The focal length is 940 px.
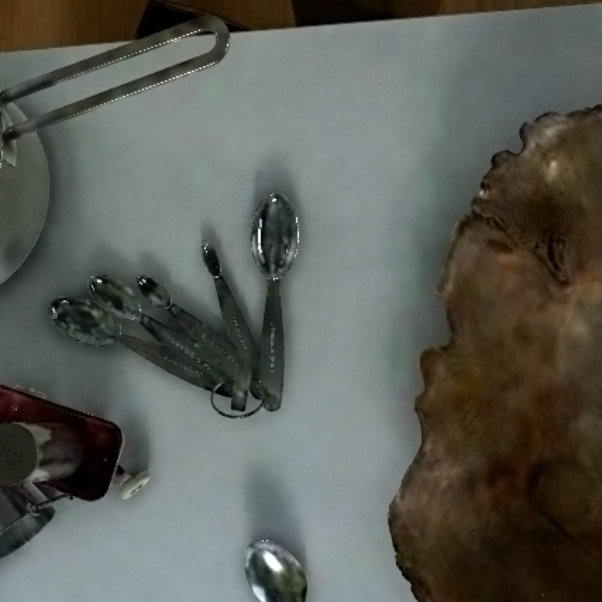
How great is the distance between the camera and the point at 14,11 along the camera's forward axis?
1394 millimetres

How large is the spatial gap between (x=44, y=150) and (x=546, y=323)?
13.07 inches

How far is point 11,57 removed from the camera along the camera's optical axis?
0.619m

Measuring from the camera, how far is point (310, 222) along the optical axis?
1.916ft

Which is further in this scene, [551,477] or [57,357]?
[57,357]

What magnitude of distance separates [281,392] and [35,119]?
21.2 centimetres

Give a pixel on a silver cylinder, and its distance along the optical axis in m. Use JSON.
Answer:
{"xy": [30, 458], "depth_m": 0.472}

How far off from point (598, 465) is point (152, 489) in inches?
10.34

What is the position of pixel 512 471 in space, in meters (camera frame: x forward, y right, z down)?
(0.539, 0.120, 0.098)

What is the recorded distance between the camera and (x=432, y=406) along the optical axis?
520 mm

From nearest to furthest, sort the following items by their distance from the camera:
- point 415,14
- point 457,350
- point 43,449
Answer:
point 43,449 → point 457,350 → point 415,14

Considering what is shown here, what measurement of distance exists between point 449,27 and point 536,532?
306mm

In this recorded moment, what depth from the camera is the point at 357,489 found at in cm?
55.9

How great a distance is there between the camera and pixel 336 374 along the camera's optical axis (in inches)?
22.42

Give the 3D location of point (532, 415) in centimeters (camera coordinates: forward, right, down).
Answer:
(54.4, 13.2, 6.6)

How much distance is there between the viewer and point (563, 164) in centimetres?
53.4

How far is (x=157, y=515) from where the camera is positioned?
1.865ft

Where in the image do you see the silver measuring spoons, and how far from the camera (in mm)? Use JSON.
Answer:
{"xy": [178, 351], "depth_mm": 575}

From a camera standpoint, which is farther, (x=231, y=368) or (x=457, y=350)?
(x=231, y=368)
